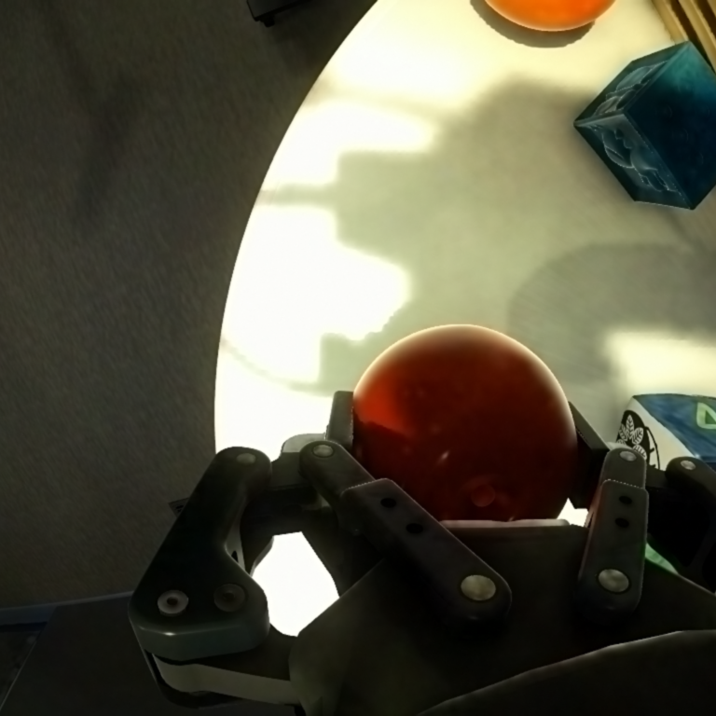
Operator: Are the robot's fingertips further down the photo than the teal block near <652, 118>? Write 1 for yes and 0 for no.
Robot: 1
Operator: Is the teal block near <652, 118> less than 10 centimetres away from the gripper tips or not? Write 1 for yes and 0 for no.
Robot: 0
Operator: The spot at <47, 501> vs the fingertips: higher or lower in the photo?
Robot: lower
